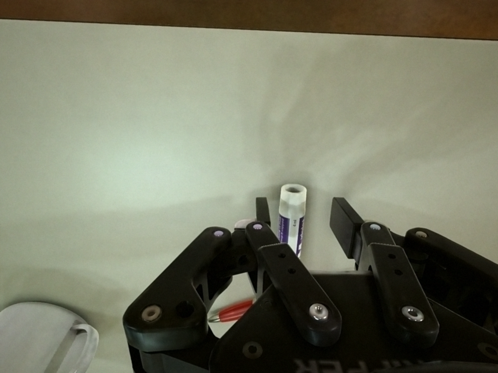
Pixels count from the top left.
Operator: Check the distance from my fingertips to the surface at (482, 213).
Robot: 143 millimetres from the fingertips.
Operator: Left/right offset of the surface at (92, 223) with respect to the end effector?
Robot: It comes to 152 millimetres to the left.
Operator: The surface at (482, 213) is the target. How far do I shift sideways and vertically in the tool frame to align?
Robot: Move the gripper 141 millimetres to the right and 11 millimetres down.
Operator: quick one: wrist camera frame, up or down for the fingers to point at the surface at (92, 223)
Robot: Direction: down.
